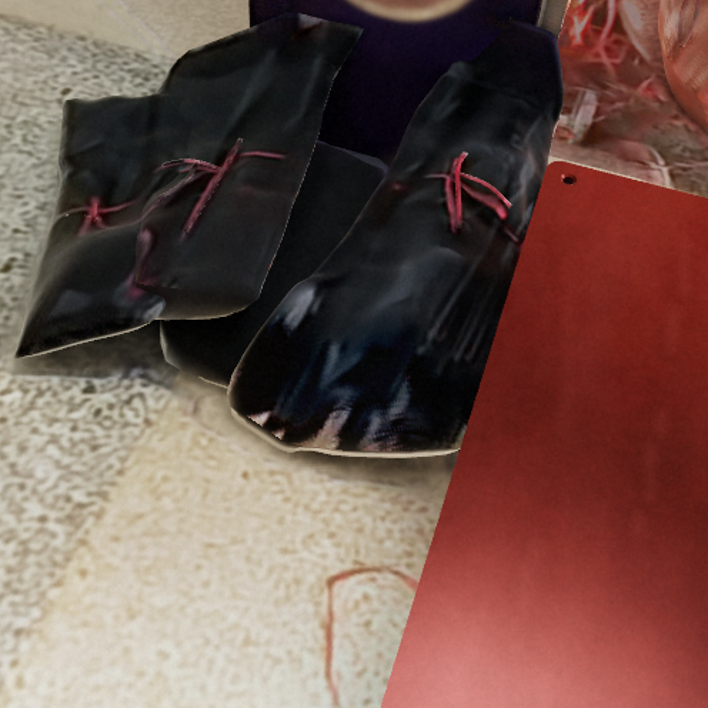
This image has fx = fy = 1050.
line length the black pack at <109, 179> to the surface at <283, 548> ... 436mm.
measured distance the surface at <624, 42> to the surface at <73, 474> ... 892mm.
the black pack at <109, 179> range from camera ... 1080mm.
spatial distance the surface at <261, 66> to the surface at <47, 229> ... 280mm.
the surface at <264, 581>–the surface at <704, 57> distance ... 759mm.
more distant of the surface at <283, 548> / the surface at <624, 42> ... The surface at <624, 42>.
